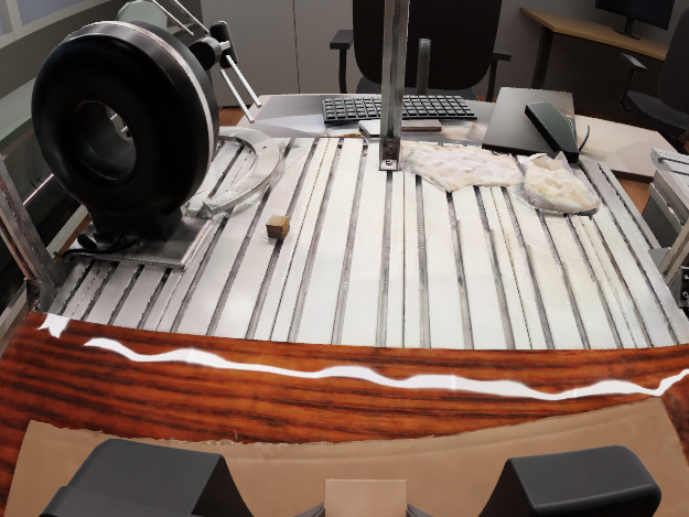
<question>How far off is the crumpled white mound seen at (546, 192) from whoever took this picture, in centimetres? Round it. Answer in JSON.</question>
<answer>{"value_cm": 51}</answer>
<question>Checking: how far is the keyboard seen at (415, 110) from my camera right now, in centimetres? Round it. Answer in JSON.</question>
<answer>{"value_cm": 72}</answer>
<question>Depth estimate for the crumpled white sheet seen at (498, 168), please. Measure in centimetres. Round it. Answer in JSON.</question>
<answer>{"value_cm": 58}</answer>
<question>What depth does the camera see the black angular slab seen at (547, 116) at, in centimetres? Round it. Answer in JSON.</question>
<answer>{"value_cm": 66}</answer>
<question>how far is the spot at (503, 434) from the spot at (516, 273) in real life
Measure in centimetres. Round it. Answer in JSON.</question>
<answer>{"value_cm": 19}</answer>
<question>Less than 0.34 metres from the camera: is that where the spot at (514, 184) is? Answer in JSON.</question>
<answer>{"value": false}</answer>
